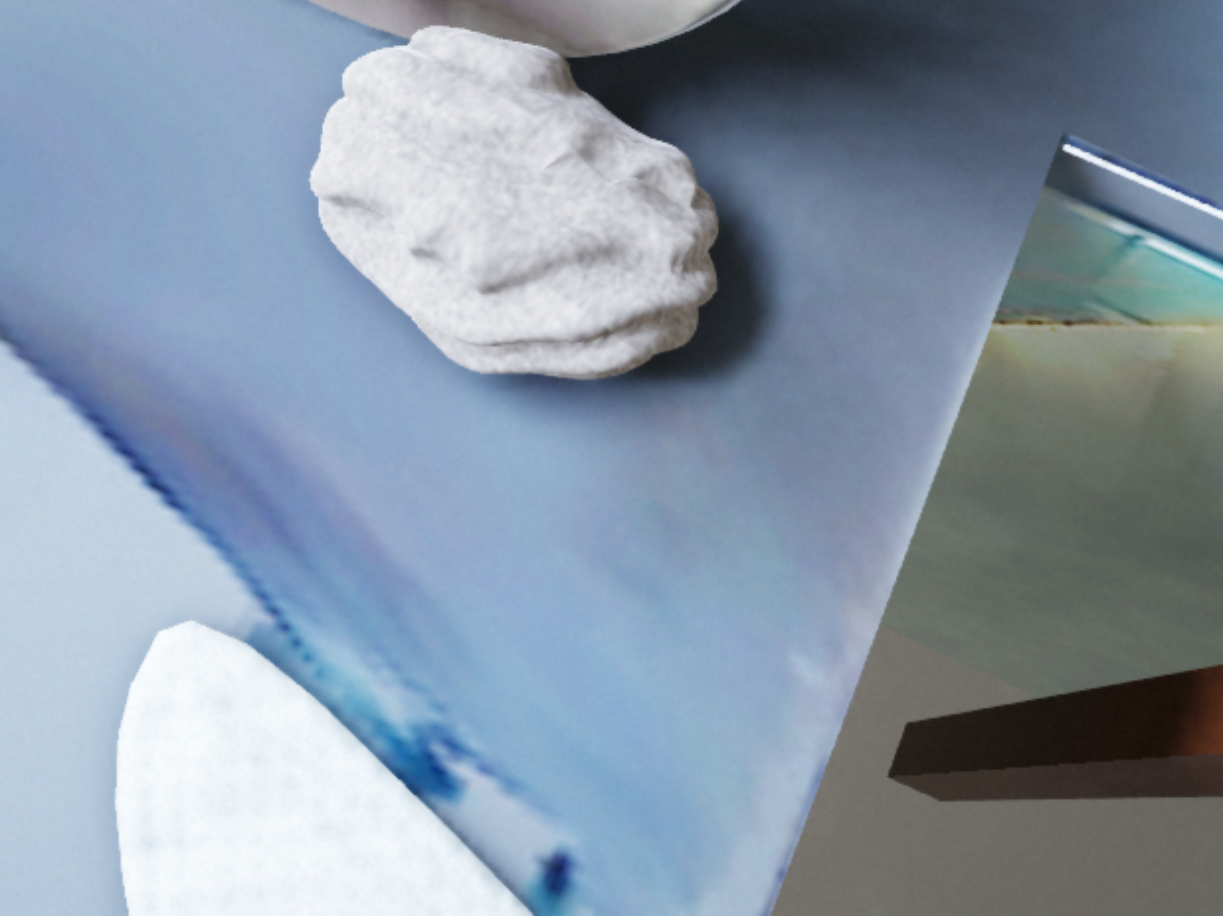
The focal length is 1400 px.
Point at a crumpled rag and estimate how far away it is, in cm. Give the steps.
Location: (462, 190)
Edge pixels: (342, 78), (680, 346)
Apparent span = √((680 - 342)² + (346 - 78)²) = 431 px
Physical span ≈ 13.3 cm
Distance from the camera = focal length × physical span / apparent span = 1400 × 13.3 / 431 = 43.2 cm
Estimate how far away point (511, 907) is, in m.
0.397
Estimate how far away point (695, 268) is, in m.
0.427
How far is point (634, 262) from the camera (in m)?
0.418
